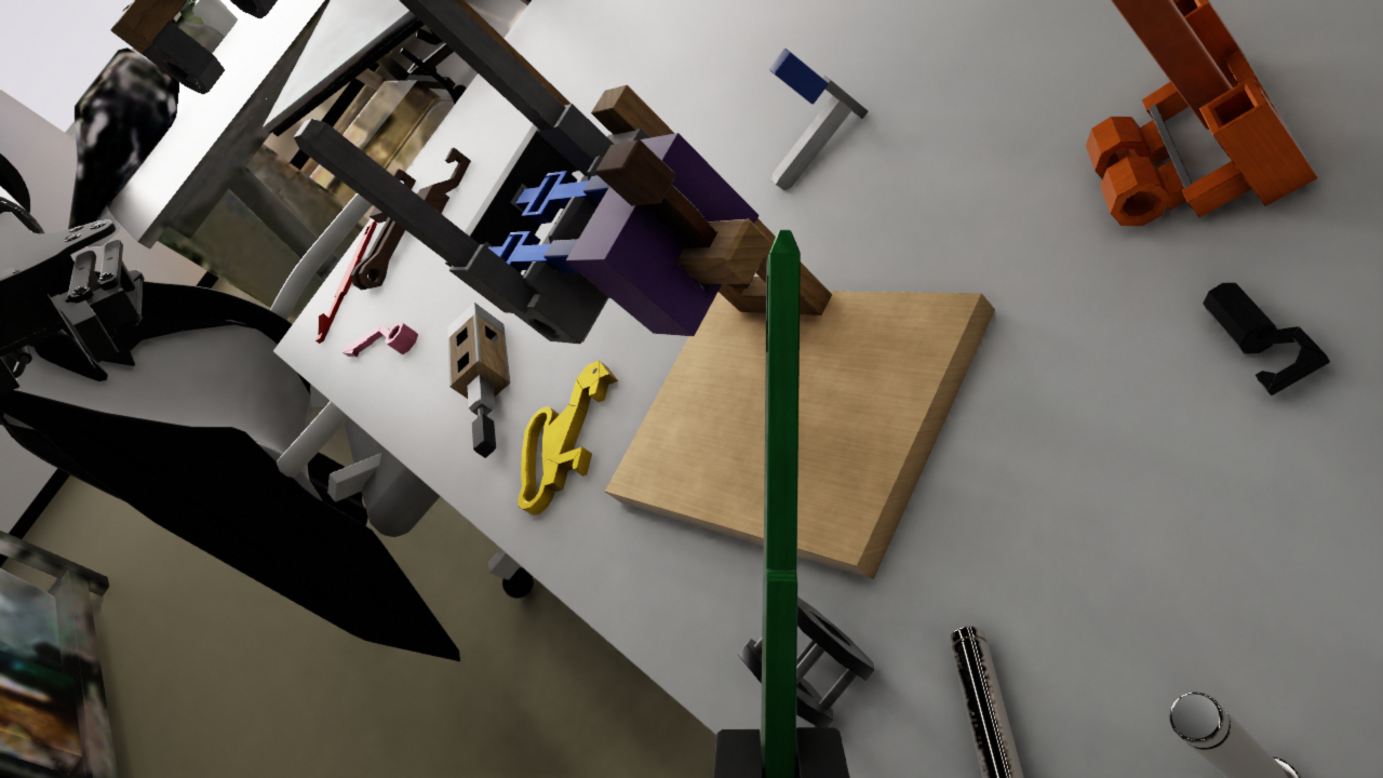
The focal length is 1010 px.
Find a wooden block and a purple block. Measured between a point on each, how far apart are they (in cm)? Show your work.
Wooden block: pixel (483, 340), depth ≈ 67.8 cm
Purple block: pixel (639, 277), depth ≈ 33.3 cm
Difference in the image plane ≈ 12.2 cm
Depth difference = 67.8 - 33.3 = 34.5 cm
Distance = sqrt(difference in the image plane^2 + depth difference^2) = sqrt(12.2^2 + 34.5^2) = 36.6 cm
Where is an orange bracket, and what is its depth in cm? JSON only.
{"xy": [1230, 95], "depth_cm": 34.3}
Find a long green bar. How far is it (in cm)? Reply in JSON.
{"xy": [782, 756], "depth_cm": 16.2}
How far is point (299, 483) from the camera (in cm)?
126.9
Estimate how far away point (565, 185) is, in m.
0.400
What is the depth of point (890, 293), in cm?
44.9
